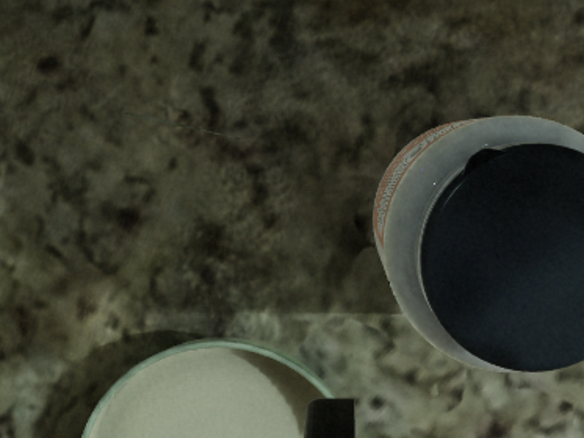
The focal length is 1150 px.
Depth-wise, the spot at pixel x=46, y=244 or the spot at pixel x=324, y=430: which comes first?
Checking the spot at pixel x=46, y=244 against the spot at pixel x=324, y=430, the one with less depth is the spot at pixel x=324, y=430.
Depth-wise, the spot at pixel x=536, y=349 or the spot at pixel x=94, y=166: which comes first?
Checking the spot at pixel x=536, y=349 against the spot at pixel x=94, y=166, the one with less depth is the spot at pixel x=536, y=349.
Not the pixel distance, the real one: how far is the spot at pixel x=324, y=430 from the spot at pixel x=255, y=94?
The spot at pixel x=255, y=94 lies at a distance from the spot at pixel x=324, y=430 of about 6.6 inches.
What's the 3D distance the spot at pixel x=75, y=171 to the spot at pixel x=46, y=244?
The distance of the spot at pixel x=75, y=171 from the spot at pixel x=46, y=244 is about 0.8 inches.
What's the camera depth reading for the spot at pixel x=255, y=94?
From the viewpoint of this photo, the spot at pixel x=255, y=94 is 11.9 inches away.
